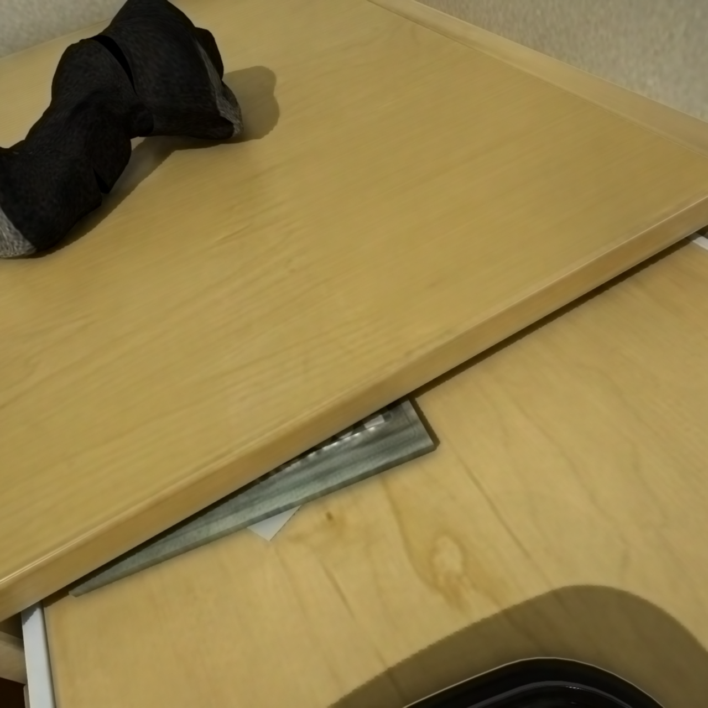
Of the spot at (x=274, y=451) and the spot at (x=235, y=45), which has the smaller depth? The spot at (x=274, y=451).
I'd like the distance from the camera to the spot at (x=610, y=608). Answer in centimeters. Maybe 18.0 cm.
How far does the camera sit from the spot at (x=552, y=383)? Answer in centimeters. It's about 23.8 cm away.
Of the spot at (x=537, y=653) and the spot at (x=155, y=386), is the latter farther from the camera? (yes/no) yes
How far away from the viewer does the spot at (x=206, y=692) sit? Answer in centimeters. About 18.6 cm from the camera.
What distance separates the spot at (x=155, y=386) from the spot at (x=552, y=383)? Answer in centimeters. Just about 16.7 cm.
